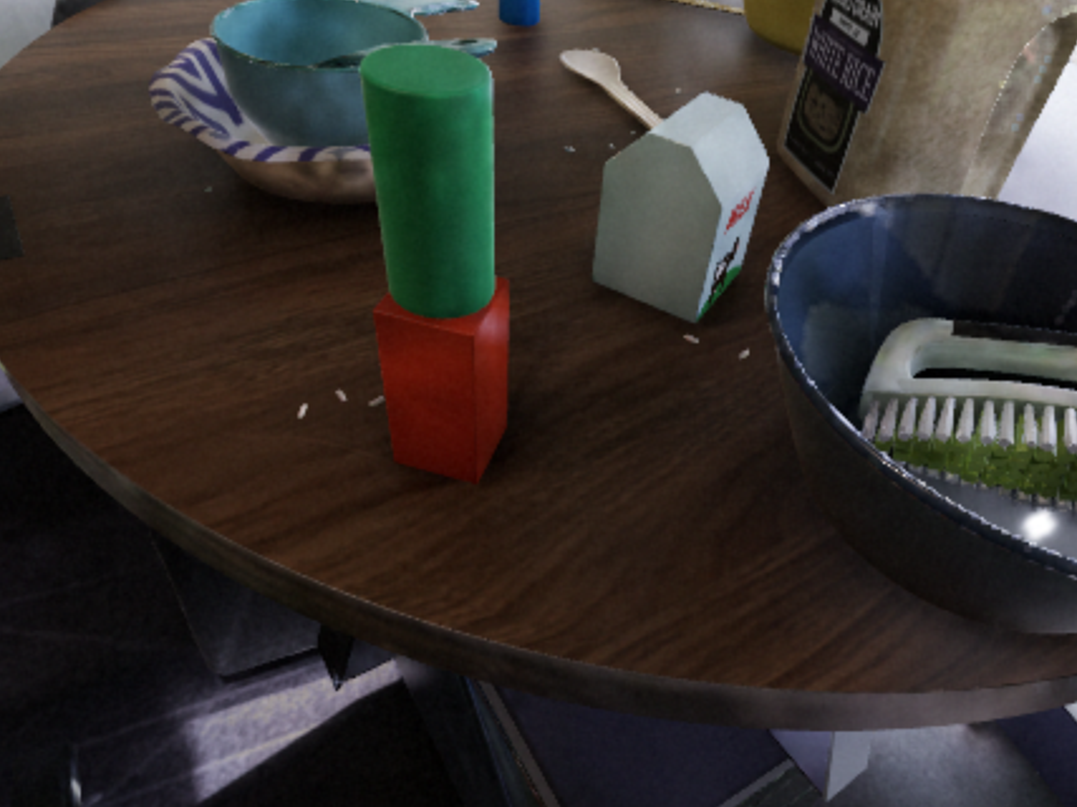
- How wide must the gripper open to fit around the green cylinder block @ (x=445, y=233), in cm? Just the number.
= 2.8
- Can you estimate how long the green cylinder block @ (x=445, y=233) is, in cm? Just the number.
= 6.4
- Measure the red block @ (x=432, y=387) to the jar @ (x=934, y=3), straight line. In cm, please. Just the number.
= 26.4
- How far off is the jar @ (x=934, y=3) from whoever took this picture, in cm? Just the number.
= 31.2
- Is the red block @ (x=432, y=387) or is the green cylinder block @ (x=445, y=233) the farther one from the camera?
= red block
